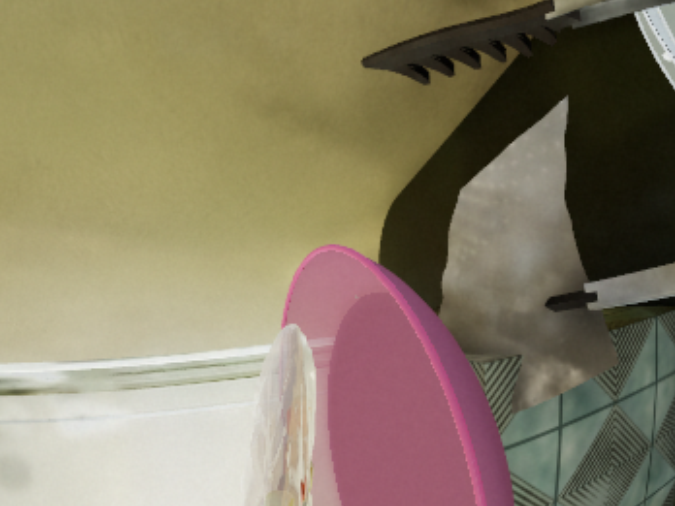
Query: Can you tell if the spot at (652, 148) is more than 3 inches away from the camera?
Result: Yes
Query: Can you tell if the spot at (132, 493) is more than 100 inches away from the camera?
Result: No
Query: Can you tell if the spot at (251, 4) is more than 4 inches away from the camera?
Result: Yes
